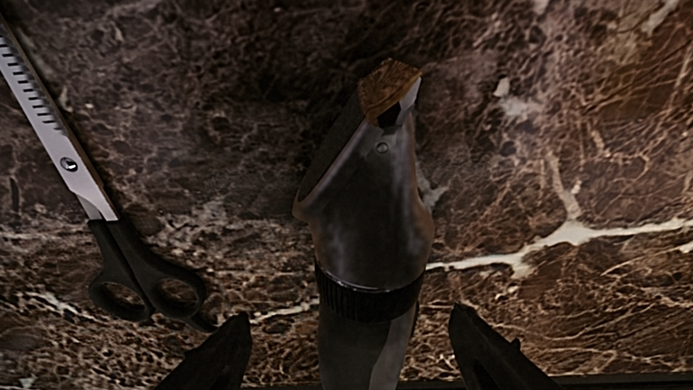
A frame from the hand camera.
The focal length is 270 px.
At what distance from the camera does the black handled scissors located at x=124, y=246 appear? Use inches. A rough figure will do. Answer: ~5 inches
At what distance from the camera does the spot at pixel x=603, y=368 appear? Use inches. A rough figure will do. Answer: ~6 inches
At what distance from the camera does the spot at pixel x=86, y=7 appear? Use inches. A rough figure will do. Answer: ~3 inches
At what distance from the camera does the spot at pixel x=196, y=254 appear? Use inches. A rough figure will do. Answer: ~5 inches
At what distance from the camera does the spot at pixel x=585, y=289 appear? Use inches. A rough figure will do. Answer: ~5 inches
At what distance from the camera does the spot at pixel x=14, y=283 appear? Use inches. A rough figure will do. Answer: ~5 inches
